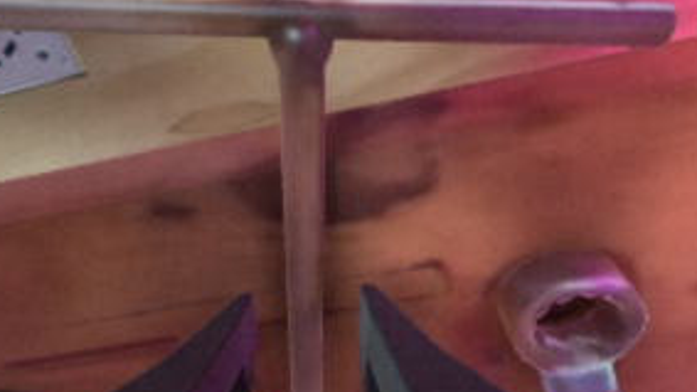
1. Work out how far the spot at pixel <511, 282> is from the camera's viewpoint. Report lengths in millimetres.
111 millimeters
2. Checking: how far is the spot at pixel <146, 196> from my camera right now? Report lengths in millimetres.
95 millimeters
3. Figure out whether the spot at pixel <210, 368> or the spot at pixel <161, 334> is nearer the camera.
the spot at pixel <210, 368>
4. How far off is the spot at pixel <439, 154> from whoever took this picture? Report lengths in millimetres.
93 millimeters
